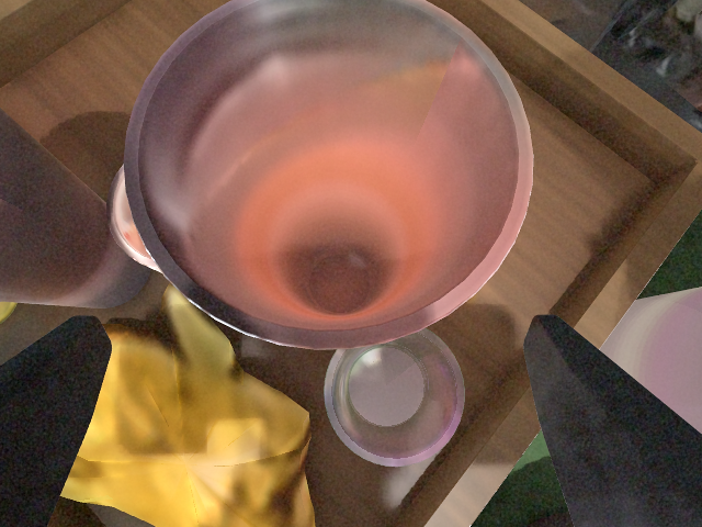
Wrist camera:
For this image, is the small glass at pixel (x=388, y=421) less than 50 centimetres away from the camera? Answer in JSON.

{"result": true}

Let me know how far beyond pixel (x=385, y=284) pixel (x=498, y=390) sits along the viewing direction. [cm] Answer in JSON.

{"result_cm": 3.8}

From the camera, how far is pixel (x=51, y=10) (cm)? Answer in JSON.

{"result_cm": 26.9}

How far does the camera sit from pixel (x=69, y=172) (cm)? Answer in JSON.

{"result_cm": 17.7}

distance from camera to pixel (x=324, y=35) (cm)? Answer in JSON.

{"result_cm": 11.4}

